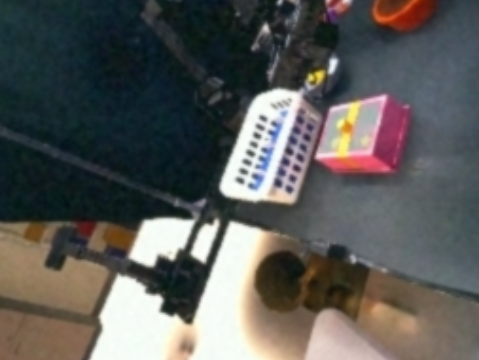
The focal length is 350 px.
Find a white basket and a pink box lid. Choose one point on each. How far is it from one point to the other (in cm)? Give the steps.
White basket: at (294, 107), depth ≈ 75.4 cm
Pink box lid: at (373, 126), depth ≈ 60.5 cm
Gap across the image ≈ 12.6 cm
Depth gap = 75.4 − 60.5 = 14.9 cm
Distance = √(gap across the image² + depth gap²) = √(12.6² + 14.9²) = 19.5 cm
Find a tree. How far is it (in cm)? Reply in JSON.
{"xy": [400, 0], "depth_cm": 70.1}
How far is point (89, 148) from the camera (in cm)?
99.0
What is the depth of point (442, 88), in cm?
60.2
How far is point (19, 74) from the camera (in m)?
0.915
